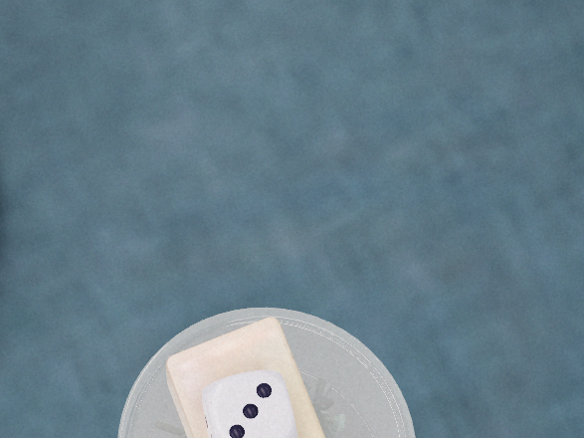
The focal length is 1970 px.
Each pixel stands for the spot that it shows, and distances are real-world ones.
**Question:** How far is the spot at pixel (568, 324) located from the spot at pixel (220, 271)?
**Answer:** 8.4 centimeters

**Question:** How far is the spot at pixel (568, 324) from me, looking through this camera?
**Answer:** 46.7 centimeters

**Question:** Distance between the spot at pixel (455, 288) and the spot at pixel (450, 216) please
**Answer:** 1.8 centimeters

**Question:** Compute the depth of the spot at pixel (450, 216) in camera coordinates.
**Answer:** 47.7 centimeters

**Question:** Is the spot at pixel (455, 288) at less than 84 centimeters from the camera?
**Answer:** Yep

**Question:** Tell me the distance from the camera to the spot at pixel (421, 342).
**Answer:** 46.4 centimeters

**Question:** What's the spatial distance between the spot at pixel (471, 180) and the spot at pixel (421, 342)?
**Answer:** 4.4 centimeters

